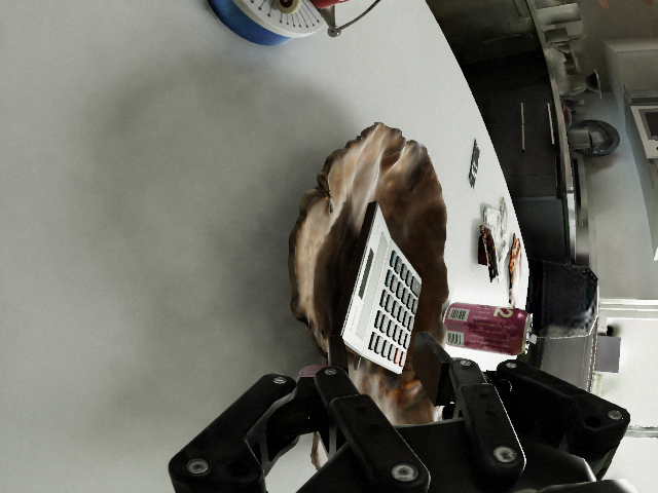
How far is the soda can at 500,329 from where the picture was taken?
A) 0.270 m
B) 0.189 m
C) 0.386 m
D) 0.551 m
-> C
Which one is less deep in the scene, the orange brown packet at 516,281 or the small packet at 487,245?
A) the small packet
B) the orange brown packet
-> A
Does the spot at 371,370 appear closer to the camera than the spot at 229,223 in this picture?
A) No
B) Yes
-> A
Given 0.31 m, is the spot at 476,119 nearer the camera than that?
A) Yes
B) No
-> B
